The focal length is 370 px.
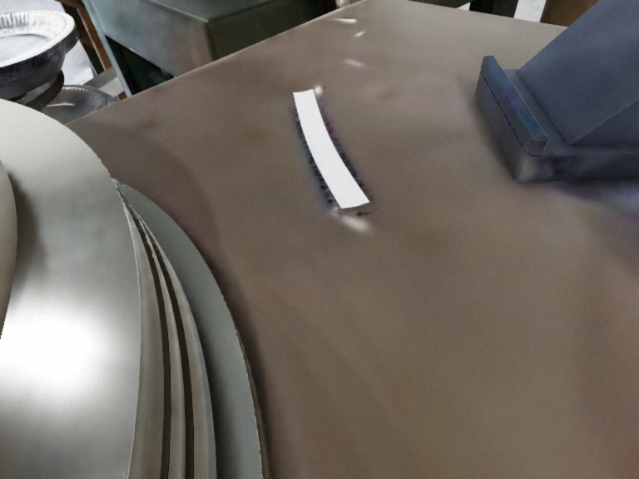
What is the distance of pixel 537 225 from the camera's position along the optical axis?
105 mm

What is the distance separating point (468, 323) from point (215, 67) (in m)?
0.182

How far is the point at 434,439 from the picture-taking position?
0.070 metres

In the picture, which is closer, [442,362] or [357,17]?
[442,362]

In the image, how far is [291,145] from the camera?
0.468ft

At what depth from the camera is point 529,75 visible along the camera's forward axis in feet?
0.457

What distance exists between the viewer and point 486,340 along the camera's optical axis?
83 millimetres

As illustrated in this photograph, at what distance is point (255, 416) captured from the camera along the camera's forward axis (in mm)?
64

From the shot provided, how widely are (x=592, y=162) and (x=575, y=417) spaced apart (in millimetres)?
76

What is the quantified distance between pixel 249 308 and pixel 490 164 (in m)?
0.092

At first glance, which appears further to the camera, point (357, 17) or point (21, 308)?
point (357, 17)

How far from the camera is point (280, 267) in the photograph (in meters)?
0.102

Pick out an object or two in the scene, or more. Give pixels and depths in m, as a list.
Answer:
- white strip (304, 104): 0.159 m

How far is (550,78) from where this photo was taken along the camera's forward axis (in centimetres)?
13.0

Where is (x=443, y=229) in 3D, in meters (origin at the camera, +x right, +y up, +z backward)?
(0.036, 0.003, -0.107)

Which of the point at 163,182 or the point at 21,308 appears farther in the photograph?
the point at 163,182

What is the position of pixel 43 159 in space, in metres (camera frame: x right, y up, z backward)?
(-0.058, 0.017, -0.078)

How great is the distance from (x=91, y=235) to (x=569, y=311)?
0.100 m
